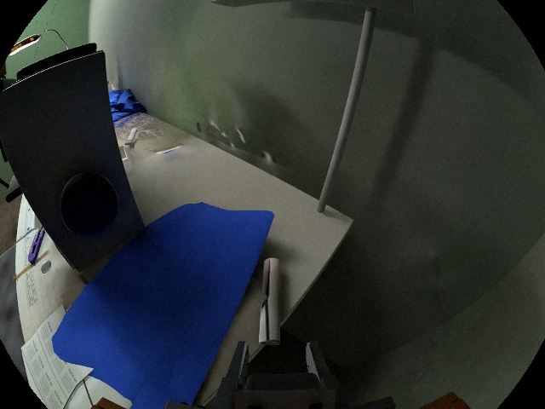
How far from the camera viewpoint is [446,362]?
218mm

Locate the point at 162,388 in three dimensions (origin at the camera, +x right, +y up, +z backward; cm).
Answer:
(-10.2, -17.0, -12.1)

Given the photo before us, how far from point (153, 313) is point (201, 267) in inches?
3.24

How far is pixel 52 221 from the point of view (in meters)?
0.143

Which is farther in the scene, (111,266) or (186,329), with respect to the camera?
(111,266)

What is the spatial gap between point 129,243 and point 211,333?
6.95 inches

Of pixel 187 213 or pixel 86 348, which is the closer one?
pixel 86 348

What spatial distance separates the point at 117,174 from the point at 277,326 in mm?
247

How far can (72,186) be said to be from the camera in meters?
0.136

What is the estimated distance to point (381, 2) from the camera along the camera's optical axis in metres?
0.119

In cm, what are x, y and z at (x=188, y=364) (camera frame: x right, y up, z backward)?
(-8.1, -15.4, -14.9)

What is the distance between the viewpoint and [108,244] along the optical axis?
0.225 meters

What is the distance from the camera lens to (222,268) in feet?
0.766

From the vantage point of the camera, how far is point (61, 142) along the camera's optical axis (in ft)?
0.414

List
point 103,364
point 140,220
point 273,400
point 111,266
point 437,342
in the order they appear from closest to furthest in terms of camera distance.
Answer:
point 273,400, point 103,364, point 111,266, point 140,220, point 437,342

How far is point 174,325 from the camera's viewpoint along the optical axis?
177mm

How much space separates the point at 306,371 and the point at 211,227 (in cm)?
87.2
